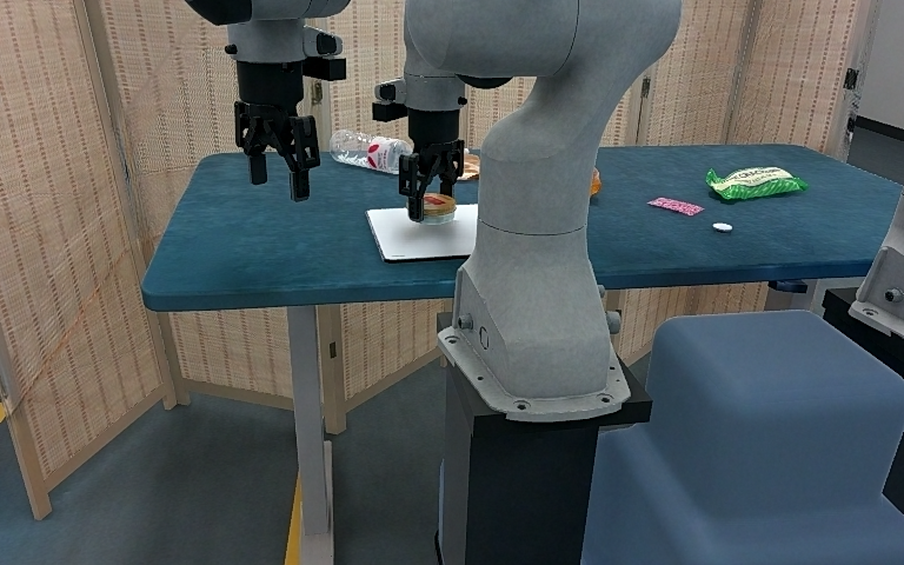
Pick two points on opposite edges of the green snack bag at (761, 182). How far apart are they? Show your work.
Actual span: about 18.6 cm
Endpoints: (708, 185), (801, 180)
Span in pixels = sqrt((801 - 708)^2 + (185 - 180)^2) = 93 px
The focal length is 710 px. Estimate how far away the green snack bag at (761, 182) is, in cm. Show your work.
Depth = focal length * actual span / span in pixels = 710 * 18.6 / 93 = 142.0 cm
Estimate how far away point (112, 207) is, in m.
1.68
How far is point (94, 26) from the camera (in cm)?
158.7
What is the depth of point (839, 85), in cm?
159.2
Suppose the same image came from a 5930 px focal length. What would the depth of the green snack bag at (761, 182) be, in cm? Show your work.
Depth = focal length * actual span / span in pixels = 5930 * 18.6 / 93 = 1186.0 cm
